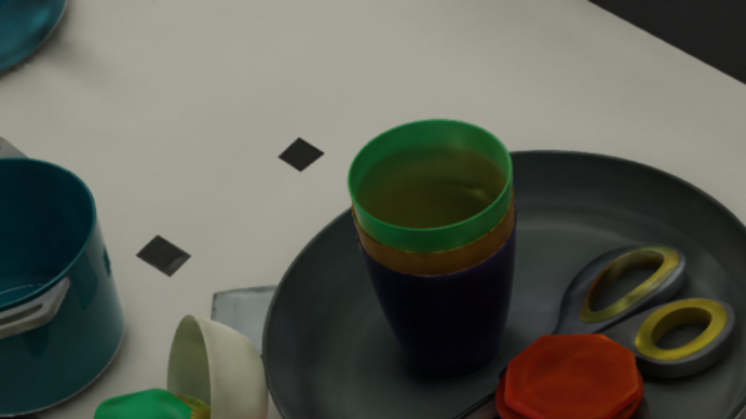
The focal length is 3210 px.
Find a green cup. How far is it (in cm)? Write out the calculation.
Pixel: (447, 172)
Opposite edges: (347, 185), (511, 185)
Size in the image = 511 - 347 = 164 px
Actual size ≈ 7.8 cm
Depth = focal length * actual size / size in the image = 3210 * 7.8 / 164 = 152.7 cm
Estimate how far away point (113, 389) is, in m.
1.622
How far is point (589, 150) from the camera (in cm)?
168.0
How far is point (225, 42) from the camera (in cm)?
179.9
